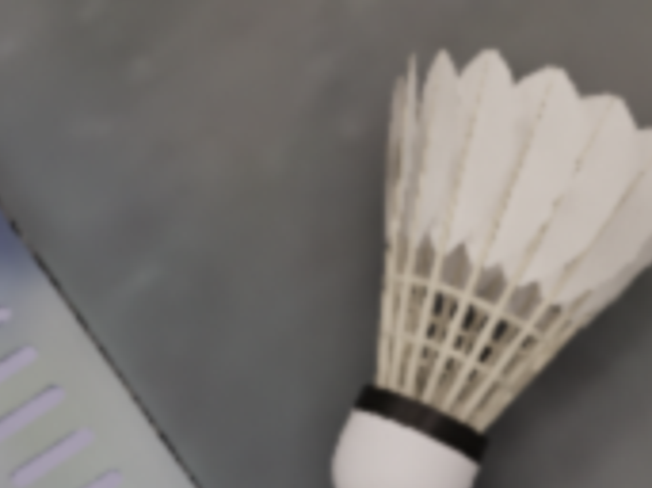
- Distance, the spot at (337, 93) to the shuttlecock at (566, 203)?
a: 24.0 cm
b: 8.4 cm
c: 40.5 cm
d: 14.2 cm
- b
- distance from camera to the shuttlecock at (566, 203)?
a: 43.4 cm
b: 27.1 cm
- b
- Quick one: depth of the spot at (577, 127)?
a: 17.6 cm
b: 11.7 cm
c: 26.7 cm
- c
